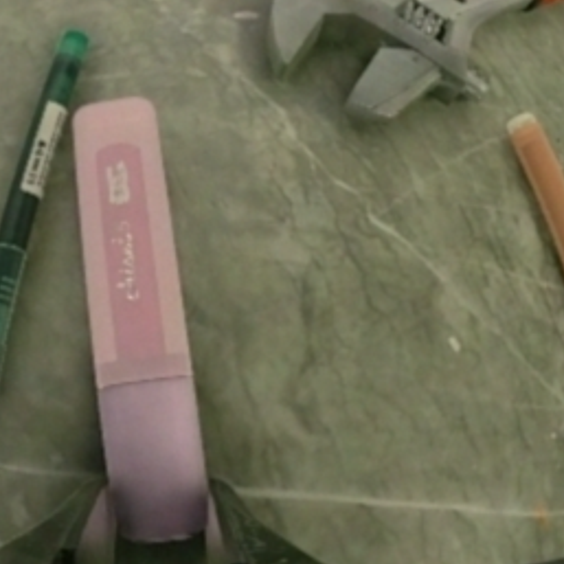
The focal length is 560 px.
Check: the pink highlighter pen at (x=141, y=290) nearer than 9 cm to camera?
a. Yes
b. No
b.
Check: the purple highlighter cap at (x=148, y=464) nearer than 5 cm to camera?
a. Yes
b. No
b.
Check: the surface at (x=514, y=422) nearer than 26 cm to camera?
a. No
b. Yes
b.
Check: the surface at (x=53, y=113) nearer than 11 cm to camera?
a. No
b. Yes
a.
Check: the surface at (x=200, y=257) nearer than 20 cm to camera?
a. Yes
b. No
a.
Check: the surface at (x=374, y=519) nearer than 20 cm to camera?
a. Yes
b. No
a.
